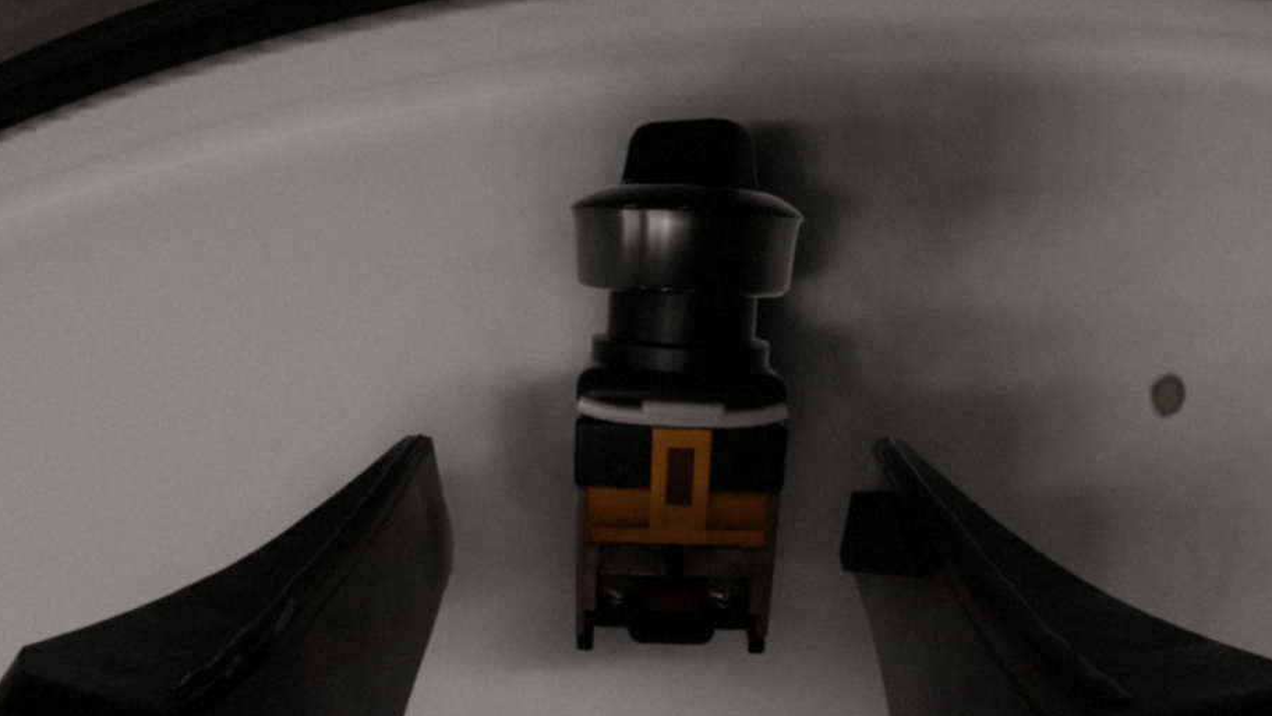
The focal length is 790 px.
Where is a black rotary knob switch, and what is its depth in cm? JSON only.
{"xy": [678, 324], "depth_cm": 10.4}
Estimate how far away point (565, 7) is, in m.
0.123
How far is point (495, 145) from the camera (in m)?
0.127
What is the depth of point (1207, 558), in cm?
14.3
